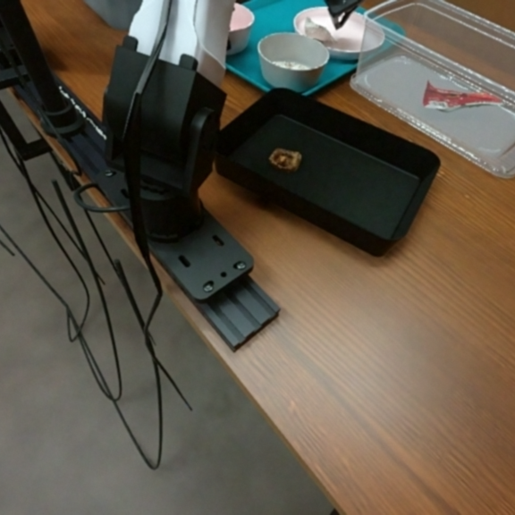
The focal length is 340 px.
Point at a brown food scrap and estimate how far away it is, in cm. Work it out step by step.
Location: (282, 155)
Opposite edges: (270, 157), (299, 163)
Span in the image = sqrt((299 - 270)^2 + (163 - 157)^2) = 30 px
True span: about 4.2 cm
Depth = focal length * true span / span in the image = 340 * 4.2 / 30 = 47.6 cm
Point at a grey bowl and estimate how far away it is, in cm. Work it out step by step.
Location: (269, 47)
Opposite edges: (259, 55), (324, 68)
Span in the image = sqrt((324 - 259)^2 + (68 - 55)^2) = 66 px
True span: about 10.7 cm
Depth = focal length * true span / span in the image = 340 * 10.7 / 66 = 55.1 cm
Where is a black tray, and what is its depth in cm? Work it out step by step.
Location: (367, 168)
Opposite edges: (233, 118), (418, 211)
Span in the image = sqrt((418 - 233)^2 + (211 - 118)^2) = 207 px
True span: about 27.6 cm
Depth = focal length * true span / span in the image = 340 * 27.6 / 207 = 45.3 cm
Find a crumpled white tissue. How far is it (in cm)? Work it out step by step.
Location: (322, 34)
Opposite edges: (305, 24), (336, 42)
Span in the image = sqrt((336 - 305)^2 + (42 - 24)^2) = 36 px
True span: about 7.0 cm
Depth = focal length * true span / span in the image = 340 * 7.0 / 36 = 66.1 cm
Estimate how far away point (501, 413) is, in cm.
32.4
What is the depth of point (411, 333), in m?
0.361
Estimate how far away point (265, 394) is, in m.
0.312
